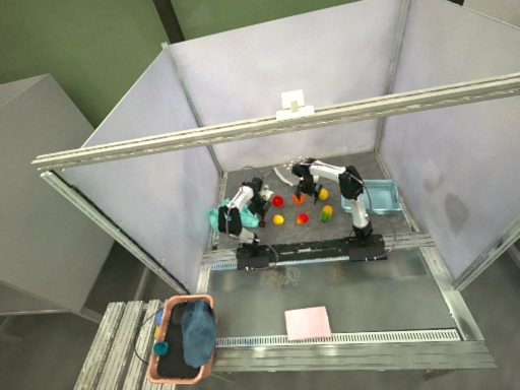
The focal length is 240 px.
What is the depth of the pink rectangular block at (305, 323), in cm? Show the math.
Physical span ≈ 18.6 cm
Endpoints: (286, 326), (327, 321)
Span in the image = √((327 - 286)² + (326 - 321)²) = 41 px
Depth = focal length · physical span / span in the image = 240 · 18.6 / 41 = 108.9 cm
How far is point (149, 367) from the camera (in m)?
0.959
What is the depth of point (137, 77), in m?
1.613
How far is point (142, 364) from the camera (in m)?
1.152
